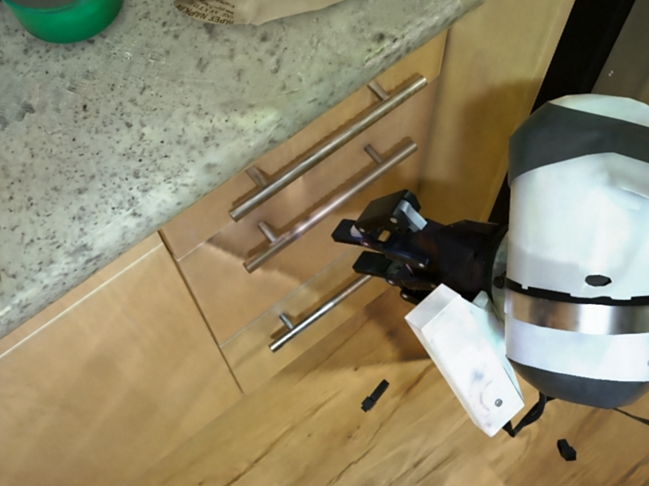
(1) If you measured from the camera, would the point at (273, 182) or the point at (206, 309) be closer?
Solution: The point at (273, 182)
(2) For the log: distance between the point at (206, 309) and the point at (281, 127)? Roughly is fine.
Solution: 0.33m
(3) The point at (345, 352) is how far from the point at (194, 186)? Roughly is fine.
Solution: 0.87m
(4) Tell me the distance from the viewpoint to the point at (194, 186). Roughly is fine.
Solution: 0.63m
